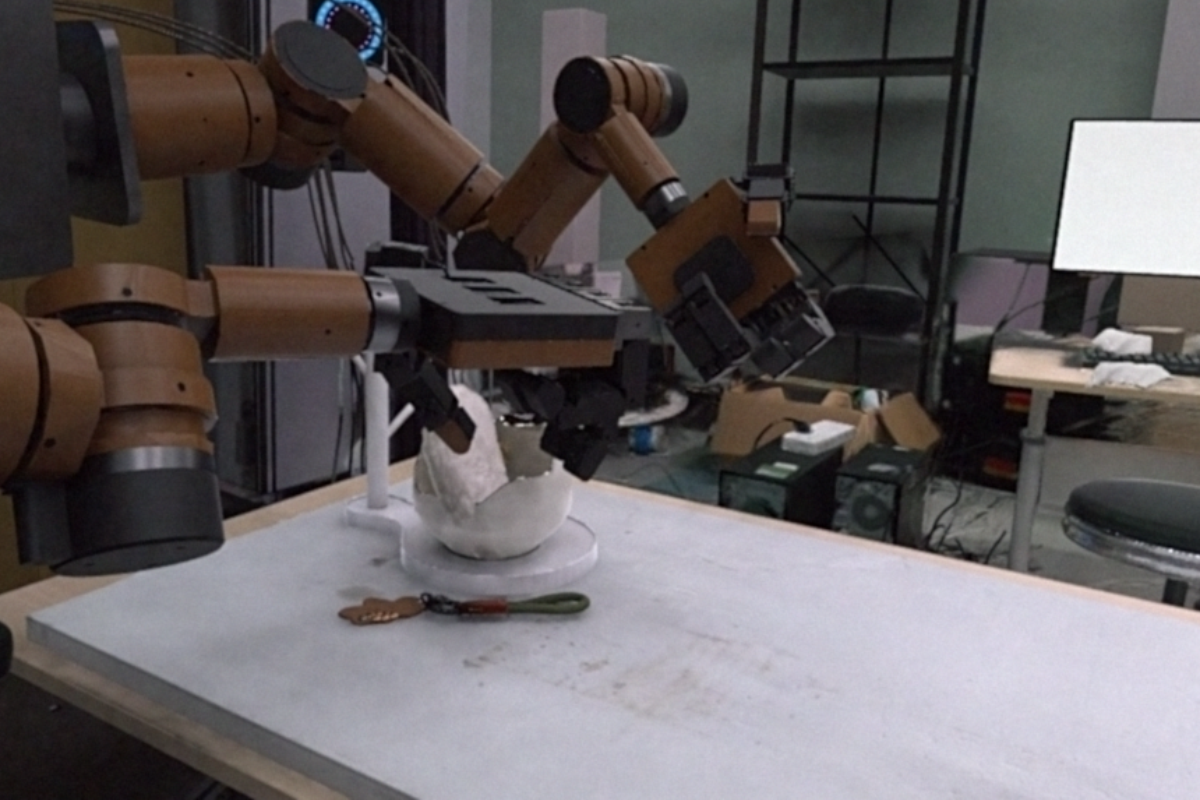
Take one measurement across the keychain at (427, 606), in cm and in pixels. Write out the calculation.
Physical size ≈ 18.7 cm
Edges: (337, 612), (588, 597)
Size in pixels = sqrt((588 - 337)^2 + (612 - 597)^2) = 251 px
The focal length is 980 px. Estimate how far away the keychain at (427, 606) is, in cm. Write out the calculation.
Depth = focal length * physical size / size in pixels = 980 * 18.7 / 251 = 73.0 cm
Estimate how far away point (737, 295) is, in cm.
90.1
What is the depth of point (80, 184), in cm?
104.7
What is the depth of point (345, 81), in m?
1.166
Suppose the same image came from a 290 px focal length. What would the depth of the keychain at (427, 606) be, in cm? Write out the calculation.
Depth = focal length * physical size / size in pixels = 290 * 18.7 / 251 = 21.6 cm
